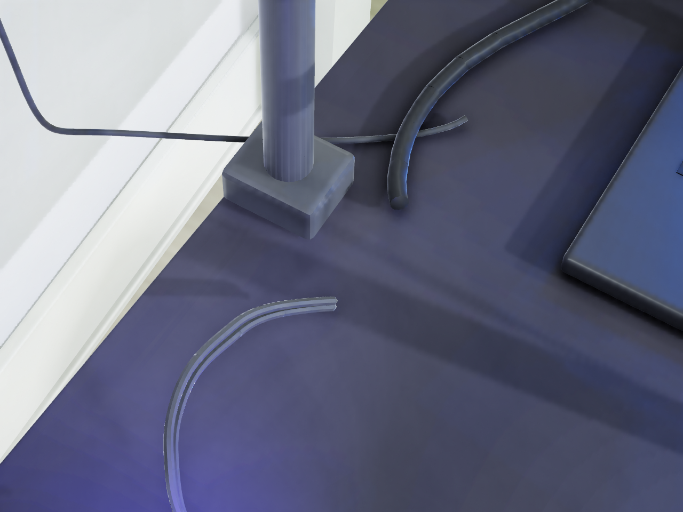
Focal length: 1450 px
Q1. Is the surface at [172, 161] more in the foreground than the surface at [349, 161]? Write 1 for yes and 0 for no.
A1. 0

Q2. Looking at this photo, what's the depth of the surface at [398, 132]? No need to be exact. Say it as you would aloud.
A2. Ninety-nine centimetres.

Q3. Say which is nearer to the lens: the surface at [135, 141] or the surface at [52, 477].
A3. The surface at [52, 477].

Q4. Measure the straight-line distance from the surface at [135, 141] to the surface at [398, 132]. No need to be exact. Say it as you would aloud.
A4. Seventy-three centimetres.

